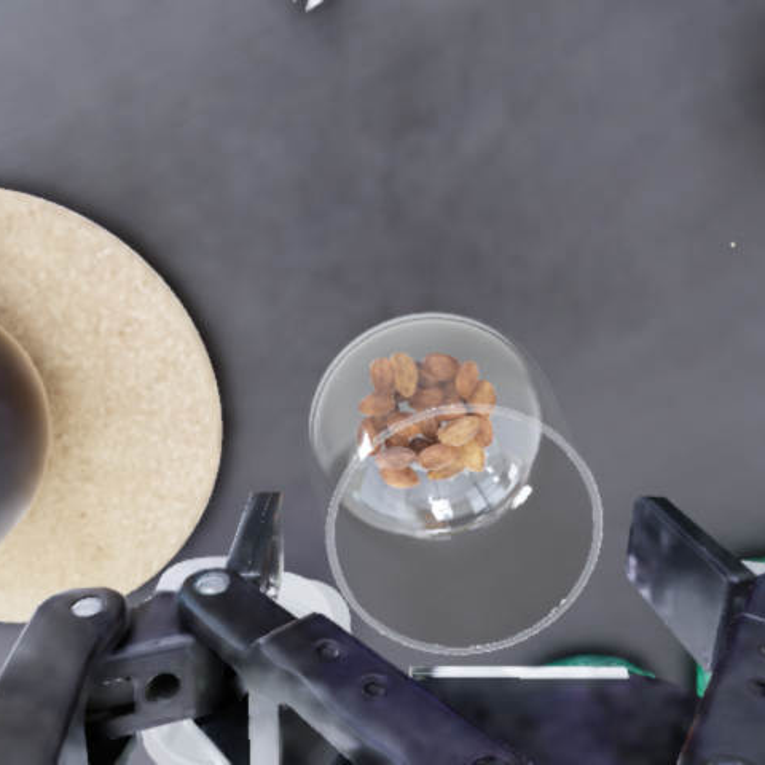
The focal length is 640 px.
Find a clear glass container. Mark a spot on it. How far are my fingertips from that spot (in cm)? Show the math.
Where the fingertips would meet: pixel (448, 507), depth ≈ 16.8 cm
Clear glass container: pixel (485, 579), depth ≈ 20.5 cm
Forward = object depth − fingertip depth = 20.5 − 16.8 = 3.7 cm
Right of the fingertips ≈ 1.7 cm
Down from the fingertips ≈ 3.0 cm
Total distance = √(forward² + right² + down²) = √(3.7² + 1.7² + 3.0²) = 5.1 cm
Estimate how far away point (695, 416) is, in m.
0.267
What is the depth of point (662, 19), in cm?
22.8
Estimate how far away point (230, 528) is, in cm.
27.8
